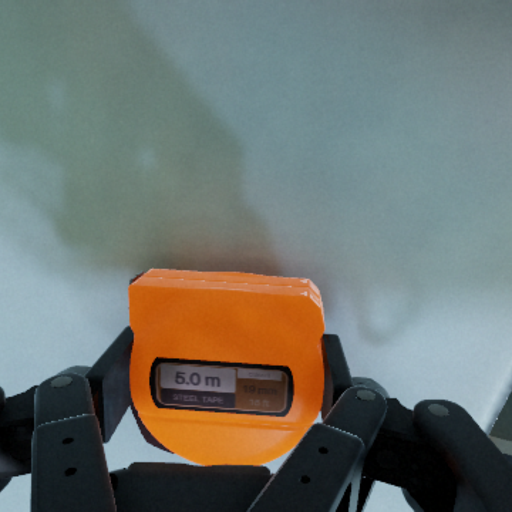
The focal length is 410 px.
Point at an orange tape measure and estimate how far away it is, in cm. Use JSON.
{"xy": [255, 373], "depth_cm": 13.4}
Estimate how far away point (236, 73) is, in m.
0.15
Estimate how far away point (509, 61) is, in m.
0.15
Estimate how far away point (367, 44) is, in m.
0.15
